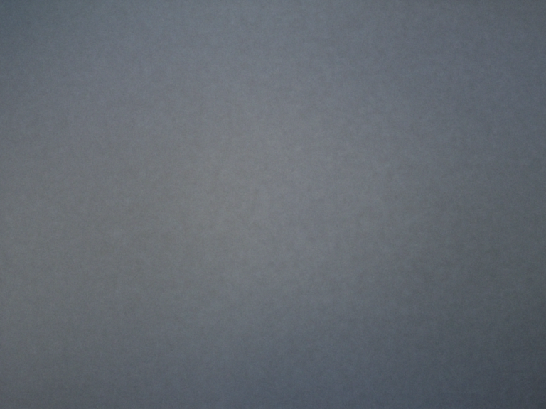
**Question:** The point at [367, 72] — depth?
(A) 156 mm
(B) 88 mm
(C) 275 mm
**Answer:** (C) 275 mm

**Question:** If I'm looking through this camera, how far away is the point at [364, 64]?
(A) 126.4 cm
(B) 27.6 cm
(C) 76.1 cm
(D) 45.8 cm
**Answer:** (B) 27.6 cm

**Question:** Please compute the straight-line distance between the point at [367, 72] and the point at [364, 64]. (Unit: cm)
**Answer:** 0.3 cm.

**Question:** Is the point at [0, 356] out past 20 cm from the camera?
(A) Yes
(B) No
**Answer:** (A) Yes

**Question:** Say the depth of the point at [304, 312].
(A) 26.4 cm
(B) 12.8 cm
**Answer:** (A) 26.4 cm

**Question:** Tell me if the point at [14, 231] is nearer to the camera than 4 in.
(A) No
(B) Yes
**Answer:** (A) No

